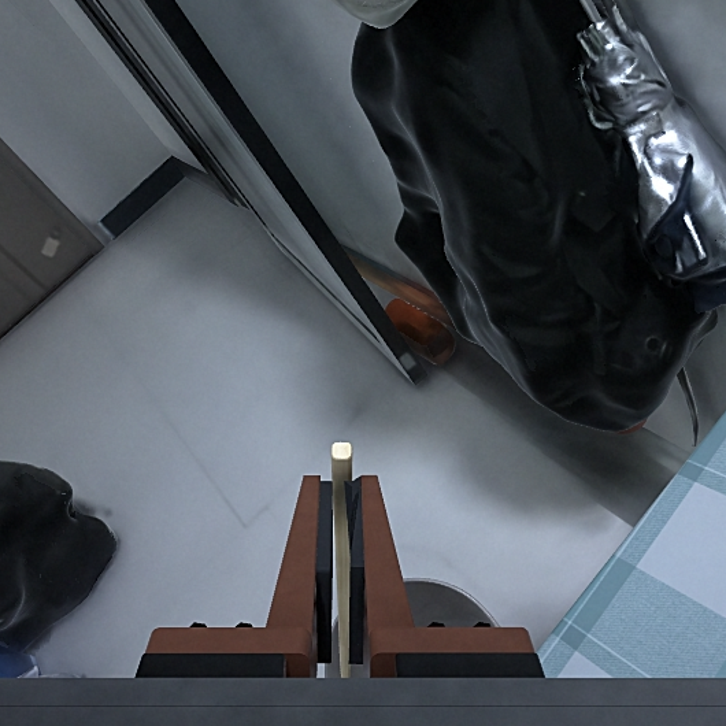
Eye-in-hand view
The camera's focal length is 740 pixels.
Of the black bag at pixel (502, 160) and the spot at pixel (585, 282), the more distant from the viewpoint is the spot at pixel (585, 282).
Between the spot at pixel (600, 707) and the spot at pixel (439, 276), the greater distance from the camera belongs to the spot at pixel (439, 276).
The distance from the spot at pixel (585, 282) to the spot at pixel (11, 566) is 108.7 centimeters.
